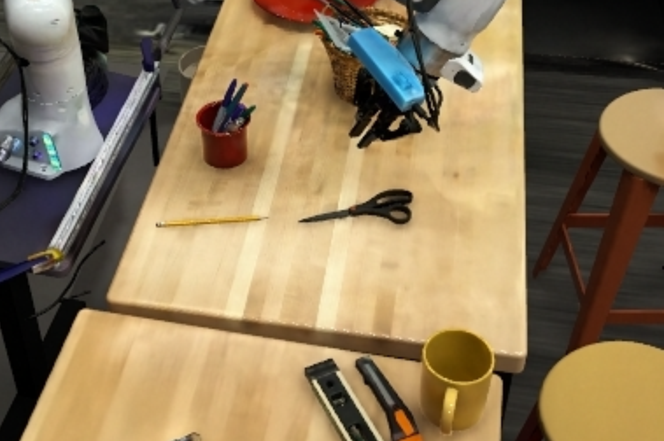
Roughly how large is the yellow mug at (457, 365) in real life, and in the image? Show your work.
True size ≈ 12.3 cm
Edges: (452, 430), (460, 329)
Size in the image = sqrt((460 - 452)^2 + (430 - 329)^2) = 101 px
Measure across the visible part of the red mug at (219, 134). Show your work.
True size ≈ 8.0 cm
Edges: (200, 134), (248, 134)
Size in the image = 248 - 200 = 48 px
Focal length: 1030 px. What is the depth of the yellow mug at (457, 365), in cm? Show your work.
Distance from the camera = focal length * true size / size in the image = 1030 * 12.3 / 101 = 125.4 cm
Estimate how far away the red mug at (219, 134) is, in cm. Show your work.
Distance from the camera = focal length * true size / size in the image = 1030 * 8.0 / 48 = 171.7 cm
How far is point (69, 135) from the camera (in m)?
1.809
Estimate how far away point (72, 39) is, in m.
1.694
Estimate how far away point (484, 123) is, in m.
1.763
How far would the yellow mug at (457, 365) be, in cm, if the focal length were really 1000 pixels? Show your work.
Distance from the camera = focal length * true size / size in the image = 1000 * 12.3 / 101 = 121.8 cm
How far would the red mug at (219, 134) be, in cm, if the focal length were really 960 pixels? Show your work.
Distance from the camera = focal length * true size / size in the image = 960 * 8.0 / 48 = 160.0 cm
